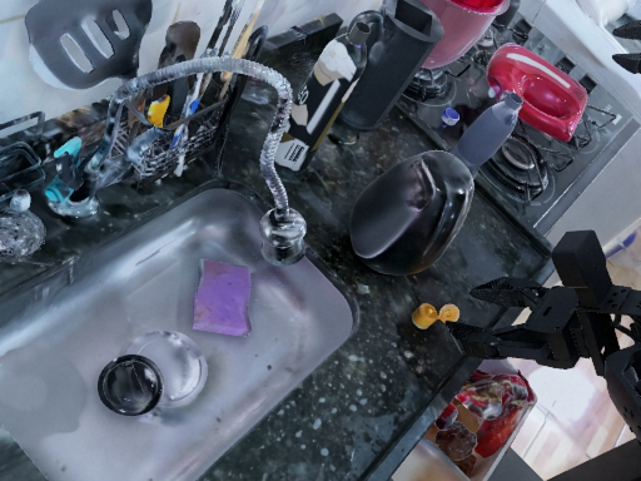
what depth is the chrome flexible tap near 284,236 at
(Unit: inches) Roughly is fine. Return JSON. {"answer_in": 28}
The slotted turner near 43,26 — depth? (Unit: inches) Roughly is fine. Return JSON. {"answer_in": 26}
Estimate the real-world distance between point 413,346 and point 402,268. (Unit: inches) Roughly is fine. Return JSON. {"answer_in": 4}
Point 402,268 — depth? (Unit: inches) Roughly is fine. Return JSON. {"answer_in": 36}
In this picture, how far from the camera is point 213,393? (Unit: inches) Roughly is fine. Return JSON. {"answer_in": 36}
How much extra distance from the camera does point 343,325 have compared with point 129,144? (Unit: inches) Roughly is fine. Return JSON. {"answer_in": 6}
How far apart are the chrome flexible tap near 284,236 and the slotted turner near 43,26 in real space, point to point? (Unit: inches) Roughly is fine. Return JSON. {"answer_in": 12}
Give the depth of point 202,213 relative to the camera. (Unit: inches) Roughly is fine. Return JSON. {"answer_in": 39}
